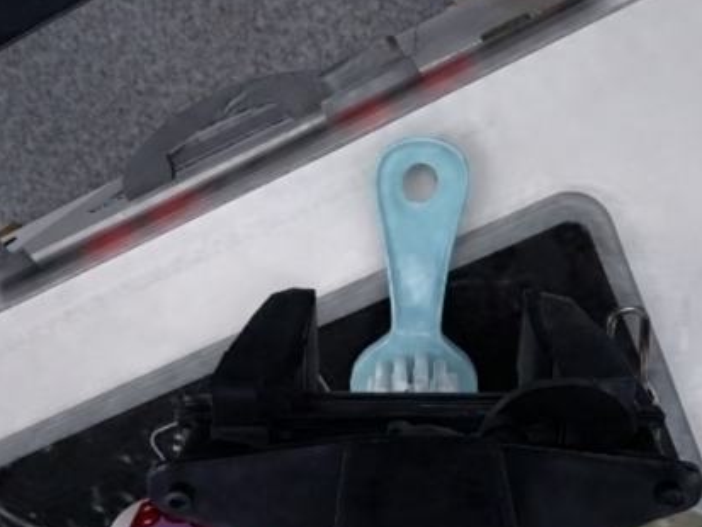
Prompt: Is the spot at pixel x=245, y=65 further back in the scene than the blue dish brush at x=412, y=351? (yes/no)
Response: Yes

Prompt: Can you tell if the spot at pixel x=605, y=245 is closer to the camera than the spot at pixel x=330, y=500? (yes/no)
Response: No

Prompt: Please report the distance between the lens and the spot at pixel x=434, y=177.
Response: 21.7 centimeters

